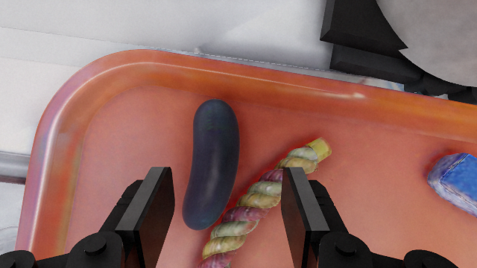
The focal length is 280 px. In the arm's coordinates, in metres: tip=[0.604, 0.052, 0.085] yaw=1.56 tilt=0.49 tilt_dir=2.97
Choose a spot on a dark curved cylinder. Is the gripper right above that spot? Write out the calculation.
Dark curved cylinder: at (209, 206)
Where the gripper would land: (224, 183)
Gap right in the image ≈ -0.007 m
Gap up in the image ≈ -0.012 m
Image right, in the arm's axes = (cos(yaw), sin(yaw)) = (cos(1.56), sin(1.56)) = (0.011, 1.000)
Image up, in the arm's axes = (-sin(yaw), cos(yaw)) = (-1.000, 0.011)
Move = gap right × image right + gap up × image up = -0.007 × (0.011, 1.000) + (-0.012) × (-1.000, 0.011) = (0.012, -0.007) m
Target = tip + move = (0.604, 0.052) + (0.012, -0.007) = (0.616, 0.045) m
Length of the move = √(0.012² + (-0.007)²) = 0.014 m
Lined up (within 0.02 m)? 0.014 < 0.02, so yes
